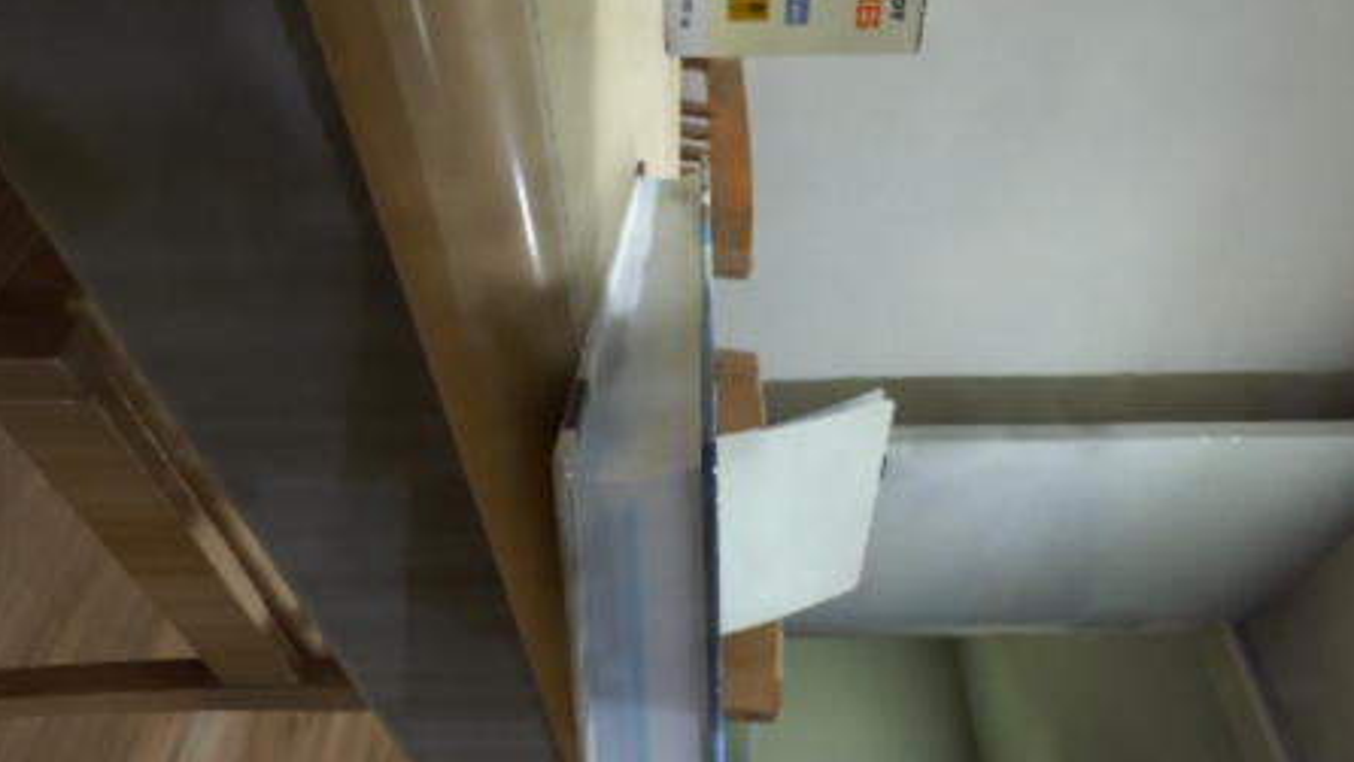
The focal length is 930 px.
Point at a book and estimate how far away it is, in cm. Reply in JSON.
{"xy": [657, 368], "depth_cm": 20.3}
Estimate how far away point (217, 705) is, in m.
0.836
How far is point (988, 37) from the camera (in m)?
1.578
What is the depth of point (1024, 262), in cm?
194.8
